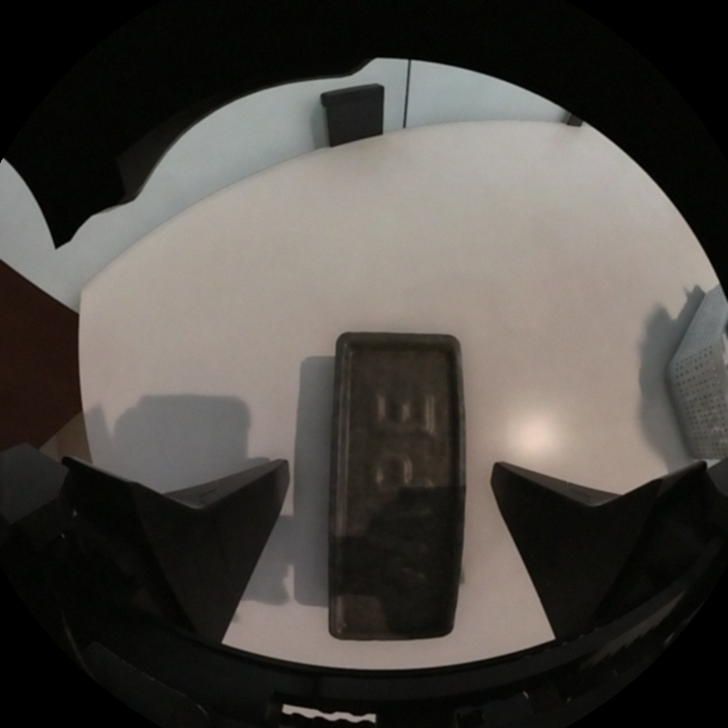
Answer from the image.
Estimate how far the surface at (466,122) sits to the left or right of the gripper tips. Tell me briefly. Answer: Close to 9 centimetres right.
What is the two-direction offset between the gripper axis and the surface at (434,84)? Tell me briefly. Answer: Move 5 centimetres right and 29 centimetres up.
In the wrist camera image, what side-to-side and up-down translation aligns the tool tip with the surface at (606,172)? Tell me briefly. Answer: Slide 29 centimetres right and 27 centimetres up.
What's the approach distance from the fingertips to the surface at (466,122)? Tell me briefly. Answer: Looks like 15 centimetres.
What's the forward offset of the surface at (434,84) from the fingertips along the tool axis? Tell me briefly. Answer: 10 centimetres.
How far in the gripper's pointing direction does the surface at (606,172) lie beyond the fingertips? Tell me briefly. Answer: About 15 centimetres along the axis.
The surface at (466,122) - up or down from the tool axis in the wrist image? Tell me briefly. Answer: Up, in its own frame.
